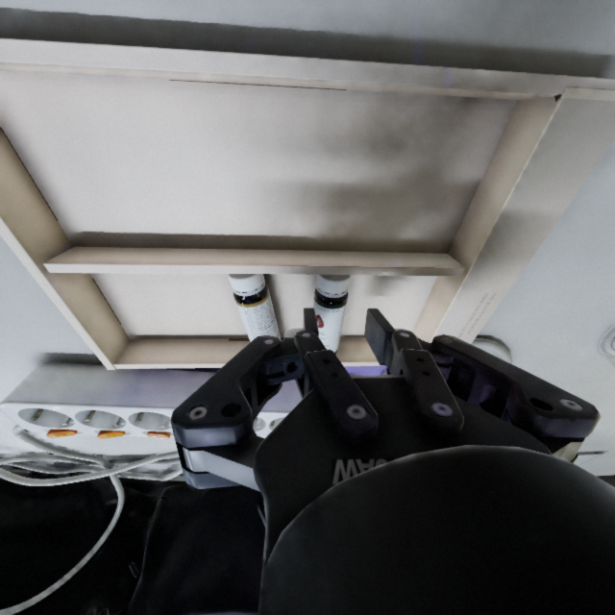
If I'm looking through this camera, how far away is the light grey power cable near (71, 456)?
=> That's 35.5 cm.
Where along the depth axis is point (91, 332), counting from the camera?
=> About 17.3 cm.
Camera distance of point (285, 114)?
=> Depth: 12.0 cm.
